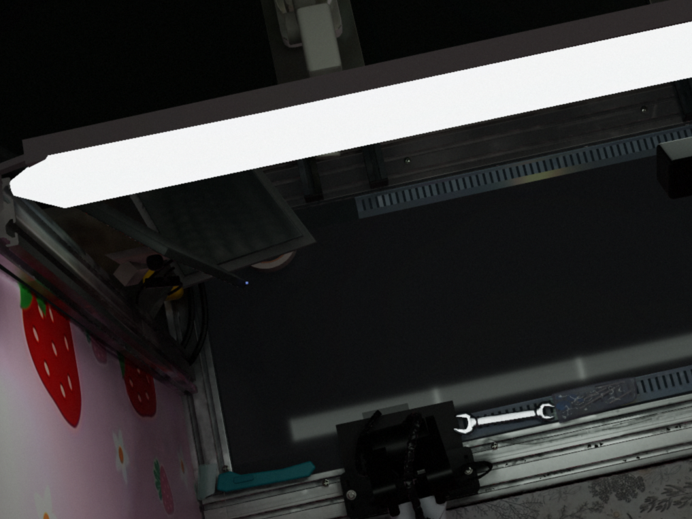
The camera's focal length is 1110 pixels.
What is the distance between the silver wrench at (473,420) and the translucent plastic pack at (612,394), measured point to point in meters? About 0.21 m, straight-line.
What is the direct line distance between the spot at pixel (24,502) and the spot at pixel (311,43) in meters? ~0.86 m
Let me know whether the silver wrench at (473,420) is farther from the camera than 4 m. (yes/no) no
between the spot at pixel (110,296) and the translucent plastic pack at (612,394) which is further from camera The translucent plastic pack at (612,394) is the more distant one.
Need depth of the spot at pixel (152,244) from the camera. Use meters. About 1.04 m.
